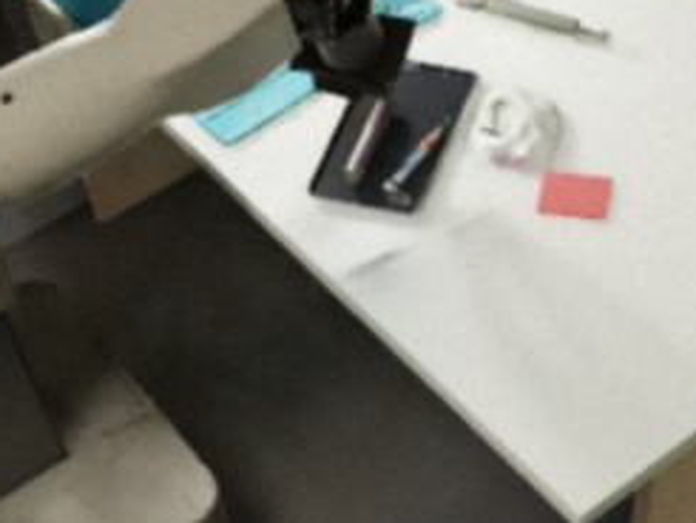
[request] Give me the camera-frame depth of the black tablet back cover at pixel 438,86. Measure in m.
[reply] The black tablet back cover at pixel 438,86 sits about 1.39 meters away.
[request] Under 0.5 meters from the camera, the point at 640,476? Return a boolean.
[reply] False
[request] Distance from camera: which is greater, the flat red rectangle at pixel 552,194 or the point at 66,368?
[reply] Probably the point at 66,368.
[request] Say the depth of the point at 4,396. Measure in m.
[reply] Approximately 1.60 meters.
